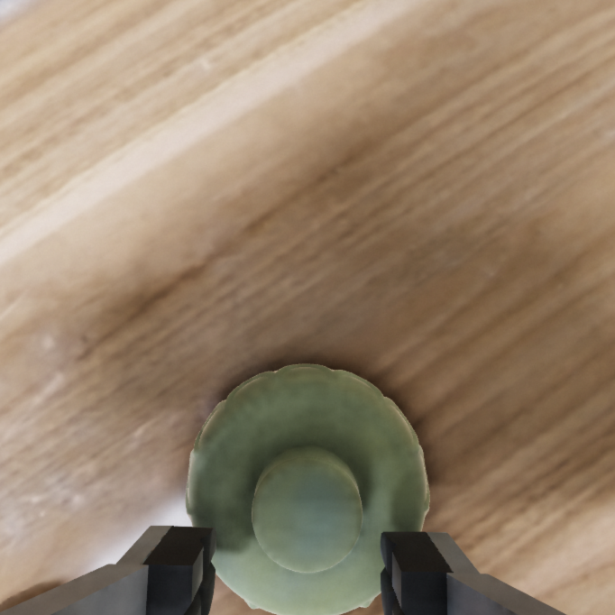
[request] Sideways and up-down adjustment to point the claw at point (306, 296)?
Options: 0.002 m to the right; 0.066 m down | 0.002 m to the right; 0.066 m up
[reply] 0.002 m to the right; 0.066 m up
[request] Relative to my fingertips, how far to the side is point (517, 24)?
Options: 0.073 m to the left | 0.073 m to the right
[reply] 0.073 m to the right
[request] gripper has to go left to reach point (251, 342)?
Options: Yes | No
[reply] Yes
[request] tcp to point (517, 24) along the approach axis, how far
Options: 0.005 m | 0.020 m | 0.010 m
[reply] 0.020 m
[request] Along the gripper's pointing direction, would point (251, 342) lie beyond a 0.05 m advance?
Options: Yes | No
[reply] No
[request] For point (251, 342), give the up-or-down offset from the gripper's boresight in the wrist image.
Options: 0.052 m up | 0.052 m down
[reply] 0.052 m up
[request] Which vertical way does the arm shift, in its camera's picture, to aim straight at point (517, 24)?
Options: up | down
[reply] up
